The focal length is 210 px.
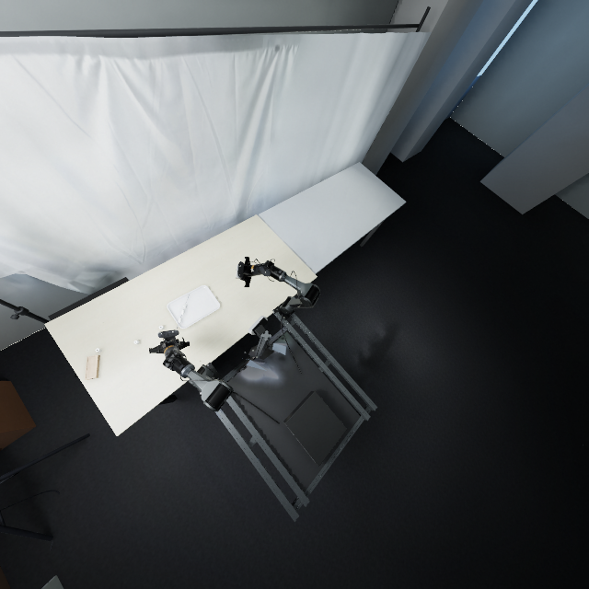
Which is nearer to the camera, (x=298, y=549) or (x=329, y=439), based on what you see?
(x=329, y=439)

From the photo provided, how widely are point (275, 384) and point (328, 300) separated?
4.350 feet

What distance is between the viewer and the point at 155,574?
1317 millimetres

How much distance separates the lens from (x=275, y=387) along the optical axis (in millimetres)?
1220

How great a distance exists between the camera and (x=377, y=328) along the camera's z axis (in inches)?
93.23

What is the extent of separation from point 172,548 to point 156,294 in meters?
1.66

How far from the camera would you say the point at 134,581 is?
4.229 feet

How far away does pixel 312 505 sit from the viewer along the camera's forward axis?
1.62 metres

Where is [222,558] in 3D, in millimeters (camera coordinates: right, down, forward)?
(-481, 1754, 1405)

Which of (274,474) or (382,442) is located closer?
(274,474)

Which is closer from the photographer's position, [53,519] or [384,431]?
[53,519]

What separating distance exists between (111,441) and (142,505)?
1.563ft

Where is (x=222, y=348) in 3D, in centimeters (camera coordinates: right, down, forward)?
(-42.0, 31.3, 122.9)

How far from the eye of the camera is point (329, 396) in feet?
4.14

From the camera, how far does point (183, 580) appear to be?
1332 millimetres

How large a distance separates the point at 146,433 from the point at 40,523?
2.131ft

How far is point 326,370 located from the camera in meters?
1.29
